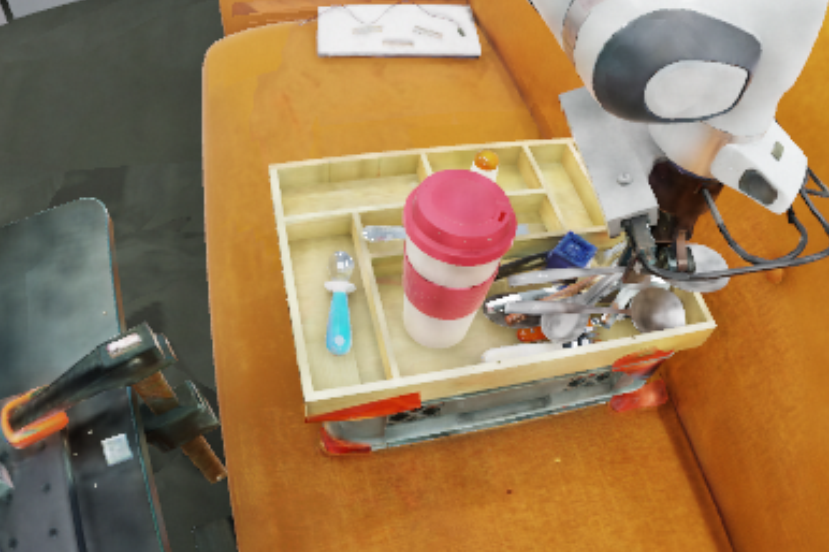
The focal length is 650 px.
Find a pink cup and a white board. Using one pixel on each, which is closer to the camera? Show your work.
Pink cup: pixel (449, 303), depth ≈ 56.6 cm
White board: pixel (430, 26), depth ≈ 115.9 cm
Compare the depths: 56.6 < 115.9
Closer: pink cup
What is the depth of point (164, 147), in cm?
161.0
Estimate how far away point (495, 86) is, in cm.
111.1
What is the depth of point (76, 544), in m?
0.28
